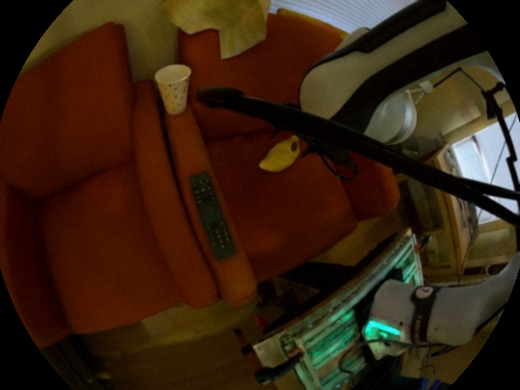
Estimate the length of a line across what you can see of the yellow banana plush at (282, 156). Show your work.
True size: about 9.0 cm
Opposite edges: (273, 147), (290, 164)
Size in pixels = sqrt((290 - 273)^2 + (164 - 147)^2) = 24 px
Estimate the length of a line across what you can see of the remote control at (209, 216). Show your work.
True size: about 4.5 cm
Opposite edges: (200, 220), (222, 212)
Size in pixels = sqrt((222 - 200)^2 + (220 - 212)^2) = 23 px
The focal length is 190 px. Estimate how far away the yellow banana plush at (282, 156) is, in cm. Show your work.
Depth = focal length * true size / size in pixels = 190 * 9.0 / 24 = 71.2 cm
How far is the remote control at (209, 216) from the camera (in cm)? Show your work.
Depth = focal length * true size / size in pixels = 190 * 4.5 / 23 = 37.2 cm
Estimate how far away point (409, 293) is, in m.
0.25
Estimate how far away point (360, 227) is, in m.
1.36
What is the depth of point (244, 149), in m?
0.66
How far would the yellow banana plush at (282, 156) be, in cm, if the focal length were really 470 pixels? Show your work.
Depth = focal length * true size / size in pixels = 470 * 9.0 / 24 = 176.2 cm
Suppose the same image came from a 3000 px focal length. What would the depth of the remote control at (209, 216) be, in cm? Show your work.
Depth = focal length * true size / size in pixels = 3000 * 4.5 / 23 = 587.0 cm
